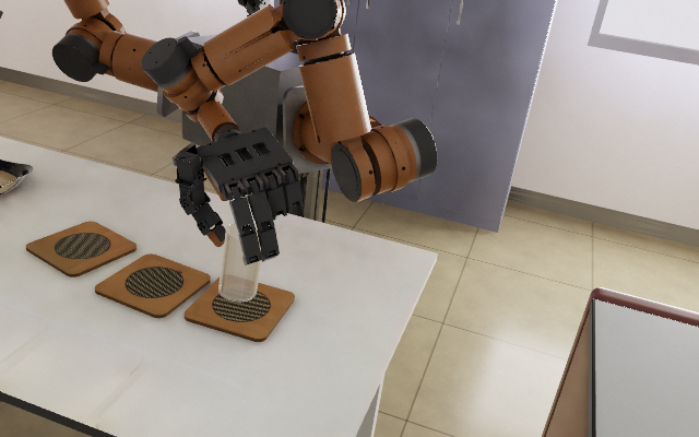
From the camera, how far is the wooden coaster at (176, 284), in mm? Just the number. 1144
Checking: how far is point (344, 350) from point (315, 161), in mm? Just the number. 568
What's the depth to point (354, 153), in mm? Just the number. 1189
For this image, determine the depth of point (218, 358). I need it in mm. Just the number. 994
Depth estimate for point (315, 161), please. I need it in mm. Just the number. 1489
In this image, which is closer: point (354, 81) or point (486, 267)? point (354, 81)
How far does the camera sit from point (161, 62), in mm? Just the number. 1075
